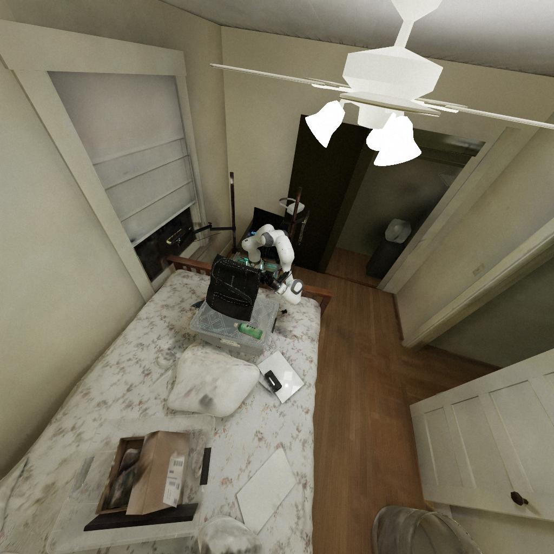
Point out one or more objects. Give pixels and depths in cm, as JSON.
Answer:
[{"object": "white pillow", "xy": [202, 377], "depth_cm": 122.6}, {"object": "brown cardboard box", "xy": [164, 450], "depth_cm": 96.5}, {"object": "black bag", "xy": [235, 299], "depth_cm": 133.7}, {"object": "white board", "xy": [279, 377], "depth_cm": 143.6}]

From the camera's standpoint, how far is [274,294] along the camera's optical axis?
1942mm

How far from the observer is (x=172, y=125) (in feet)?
5.298

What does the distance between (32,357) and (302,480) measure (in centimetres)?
164.8

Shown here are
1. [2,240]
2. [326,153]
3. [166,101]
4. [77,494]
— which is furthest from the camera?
[326,153]

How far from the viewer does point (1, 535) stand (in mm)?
850

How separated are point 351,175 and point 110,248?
2.404 metres

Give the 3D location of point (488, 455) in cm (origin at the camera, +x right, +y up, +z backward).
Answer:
(137.9, -116.4, -131.6)

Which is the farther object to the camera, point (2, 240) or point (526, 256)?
point (526, 256)

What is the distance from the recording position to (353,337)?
8.598 feet

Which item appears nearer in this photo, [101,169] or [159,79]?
[101,169]

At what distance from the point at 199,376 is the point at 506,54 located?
2.507 meters

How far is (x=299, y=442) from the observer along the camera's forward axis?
3.916ft

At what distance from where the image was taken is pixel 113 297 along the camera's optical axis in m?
1.539

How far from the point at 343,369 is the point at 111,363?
2.164m

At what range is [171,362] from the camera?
1418mm

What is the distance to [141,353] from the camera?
1411 millimetres

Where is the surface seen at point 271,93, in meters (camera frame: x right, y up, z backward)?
(-0.057, 1.844, -2.024)
